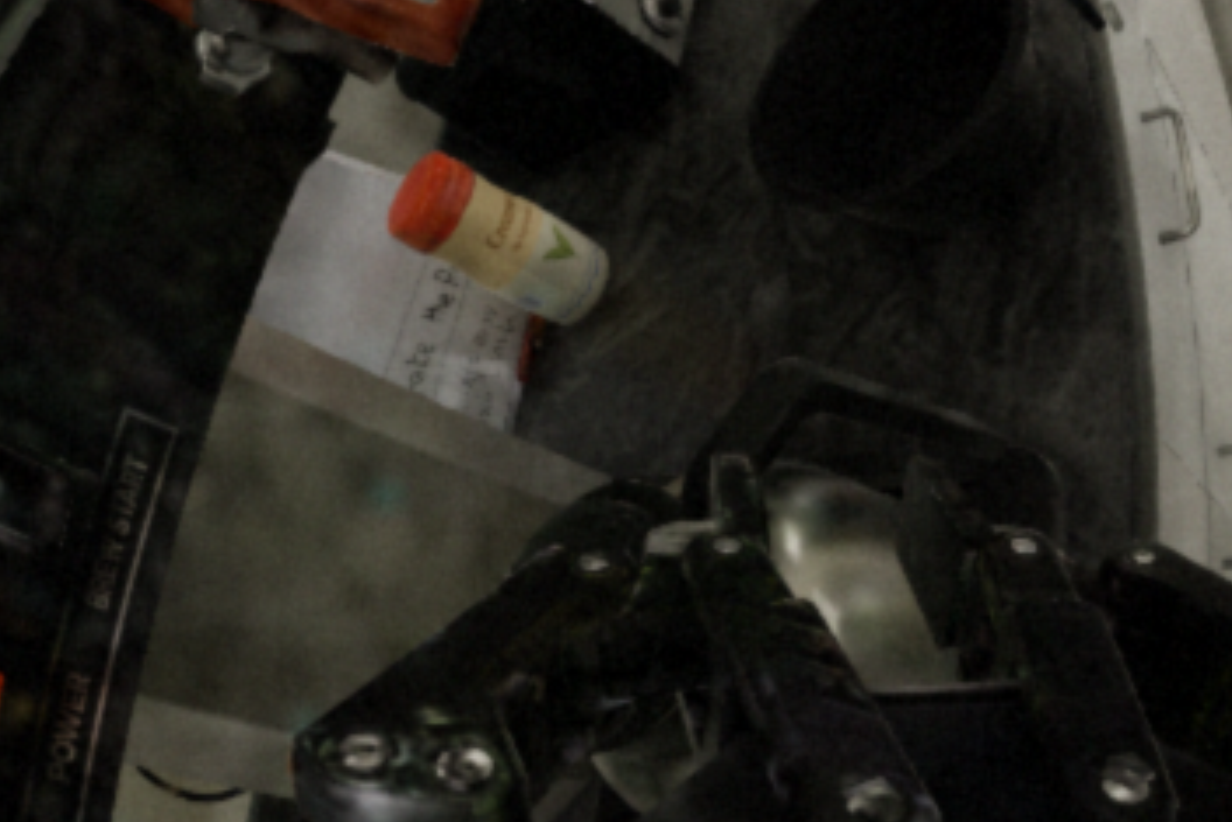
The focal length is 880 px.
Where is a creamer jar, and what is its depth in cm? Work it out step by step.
Position in the image: (491, 229)
Edge pixels: (503, 296), (551, 213)
Size in pixels = √((551 − 503)² + (296 − 213)²) = 96 px
Actual size ≈ 7.5 cm
Distance from the camera = focal length × actual size ÷ size in pixels = 880 × 7.5 ÷ 96 = 68.8 cm
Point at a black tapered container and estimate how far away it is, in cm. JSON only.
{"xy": [953, 85], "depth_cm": 50.6}
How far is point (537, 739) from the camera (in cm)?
10.0
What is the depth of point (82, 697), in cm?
11.9
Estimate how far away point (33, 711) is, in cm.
11.2
